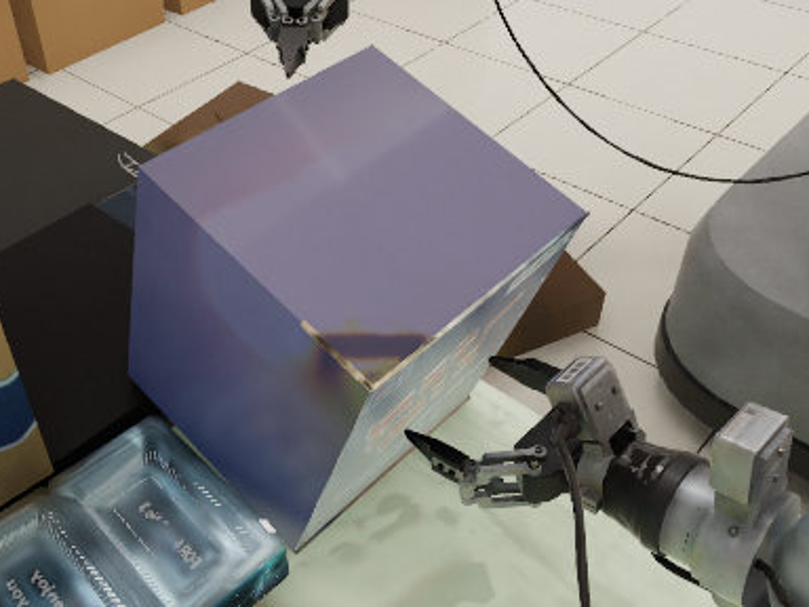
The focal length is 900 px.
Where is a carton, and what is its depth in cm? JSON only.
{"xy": [321, 296], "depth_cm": 57.2}
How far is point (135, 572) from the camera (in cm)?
68.6
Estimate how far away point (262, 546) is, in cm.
69.6
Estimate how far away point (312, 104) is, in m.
0.676
